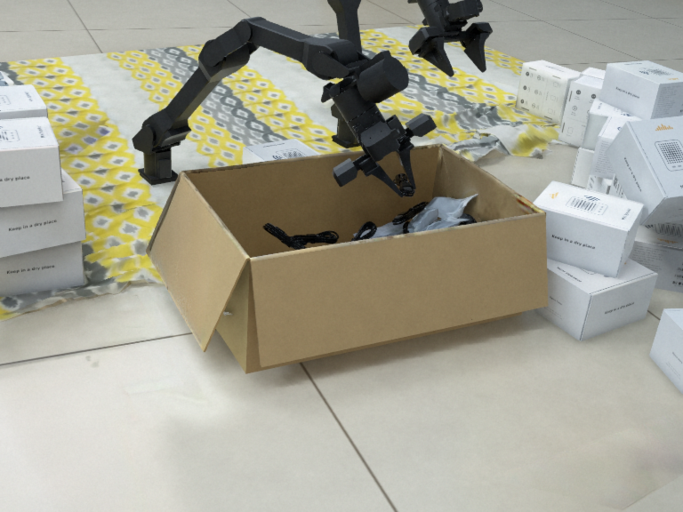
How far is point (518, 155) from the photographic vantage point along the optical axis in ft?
6.68

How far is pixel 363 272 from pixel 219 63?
1.783 ft

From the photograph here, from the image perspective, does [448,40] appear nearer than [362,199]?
No

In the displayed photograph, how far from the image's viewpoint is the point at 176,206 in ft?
4.25

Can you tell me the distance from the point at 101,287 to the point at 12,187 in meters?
0.23

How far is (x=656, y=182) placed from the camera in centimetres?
135.4

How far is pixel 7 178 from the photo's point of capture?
116.9 cm

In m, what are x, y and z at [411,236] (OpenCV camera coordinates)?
(0.100, -0.027, 1.178)

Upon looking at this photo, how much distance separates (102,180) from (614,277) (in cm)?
103.2

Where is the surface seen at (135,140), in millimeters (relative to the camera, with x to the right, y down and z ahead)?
(-420, -237, 1680)

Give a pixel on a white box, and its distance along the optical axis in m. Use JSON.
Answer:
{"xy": [590, 305], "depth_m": 1.282}

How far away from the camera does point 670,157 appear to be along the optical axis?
54.56 inches

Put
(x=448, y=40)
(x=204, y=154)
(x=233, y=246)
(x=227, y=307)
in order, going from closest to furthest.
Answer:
(x=233, y=246) → (x=227, y=307) → (x=448, y=40) → (x=204, y=154)

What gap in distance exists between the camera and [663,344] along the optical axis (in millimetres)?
1253

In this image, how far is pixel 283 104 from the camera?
2.24m

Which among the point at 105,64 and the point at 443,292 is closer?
the point at 443,292

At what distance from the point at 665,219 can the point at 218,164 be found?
94.0 centimetres

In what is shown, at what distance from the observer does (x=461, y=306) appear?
4.043ft
